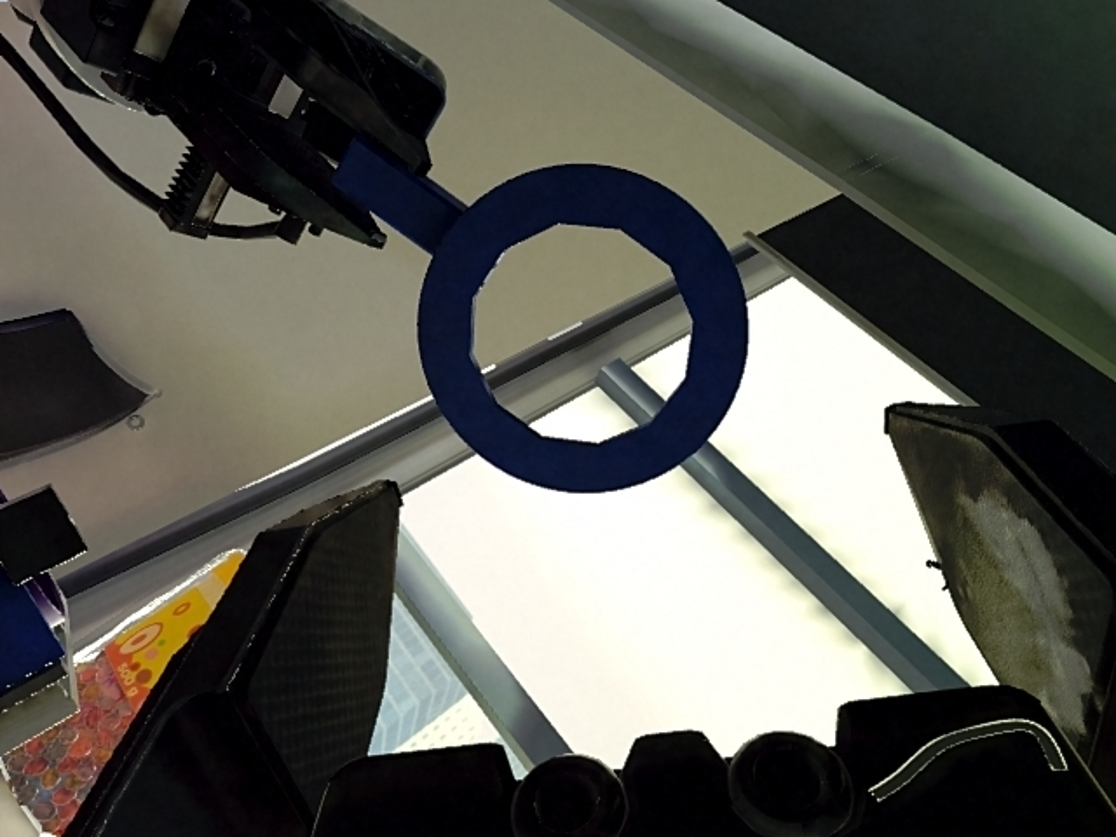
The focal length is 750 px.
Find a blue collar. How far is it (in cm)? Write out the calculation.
Pixel: (452, 360)
Edge pixels: (514, 479), (551, 165)
Size in the image = sqrt((551 - 514)^2 + (479 - 165)^2) = 316 px
Real size ≈ 6.7 cm
Distance from the camera = focal length * real size / size in the image = 750 * 6.7 / 316 = 15.9 cm
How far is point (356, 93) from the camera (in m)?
0.159
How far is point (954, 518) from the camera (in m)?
0.090
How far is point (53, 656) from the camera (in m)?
0.230
